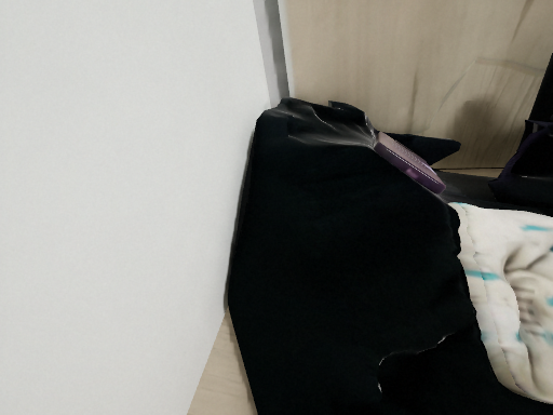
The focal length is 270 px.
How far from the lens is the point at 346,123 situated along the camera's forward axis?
13.12 inches

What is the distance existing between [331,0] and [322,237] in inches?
11.07

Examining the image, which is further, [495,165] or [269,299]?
[495,165]

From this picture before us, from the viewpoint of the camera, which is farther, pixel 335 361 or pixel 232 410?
pixel 232 410

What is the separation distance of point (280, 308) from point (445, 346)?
125 millimetres

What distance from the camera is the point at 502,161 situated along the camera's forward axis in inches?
15.47

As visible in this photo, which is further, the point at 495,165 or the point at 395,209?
the point at 495,165

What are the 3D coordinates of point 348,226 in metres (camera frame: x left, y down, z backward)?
(-0.067, 0.018, -0.250)

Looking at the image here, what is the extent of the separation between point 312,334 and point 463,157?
36.2cm

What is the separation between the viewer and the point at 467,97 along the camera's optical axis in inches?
13.79

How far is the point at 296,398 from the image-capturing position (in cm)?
19.4

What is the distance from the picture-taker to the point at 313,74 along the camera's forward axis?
1.221 ft

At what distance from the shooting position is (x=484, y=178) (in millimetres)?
296

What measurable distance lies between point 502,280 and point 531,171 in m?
0.111

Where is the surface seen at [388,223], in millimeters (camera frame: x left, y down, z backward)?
(-101, 14, -242)

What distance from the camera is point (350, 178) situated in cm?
26.0

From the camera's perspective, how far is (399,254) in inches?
8.75

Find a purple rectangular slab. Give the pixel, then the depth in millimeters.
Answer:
[404, 161], 239 millimeters
